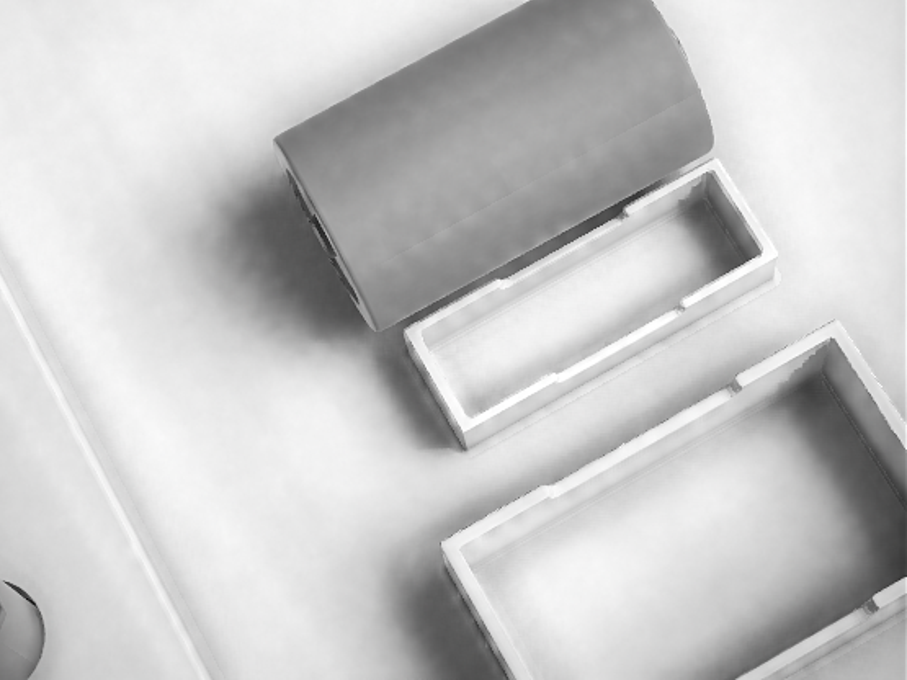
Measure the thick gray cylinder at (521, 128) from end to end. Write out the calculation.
Actual size ≈ 5.9 cm
Opposite edges: (318, 238), (681, 42)
Apparent size = sqrt((681 - 318)^2 + (238 - 42)^2) = 413 px
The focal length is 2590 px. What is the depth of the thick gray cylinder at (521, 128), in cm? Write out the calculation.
Depth = focal length * actual size / apparent size = 2590 * 5.9 / 413 = 37.0 cm
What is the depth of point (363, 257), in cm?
36.9
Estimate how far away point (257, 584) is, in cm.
38.5
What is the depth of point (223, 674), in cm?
38.1
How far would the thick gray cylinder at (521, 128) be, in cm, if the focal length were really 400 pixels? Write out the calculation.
Depth = focal length * actual size / apparent size = 400 * 5.9 / 413 = 5.7 cm
